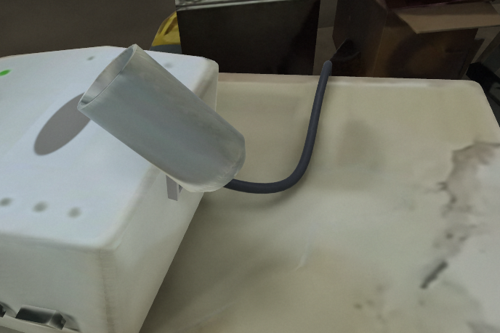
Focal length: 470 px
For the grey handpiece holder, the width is 3.0 cm.
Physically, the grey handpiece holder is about 6.4 cm in length.
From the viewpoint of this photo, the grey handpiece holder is 16.8 cm away.
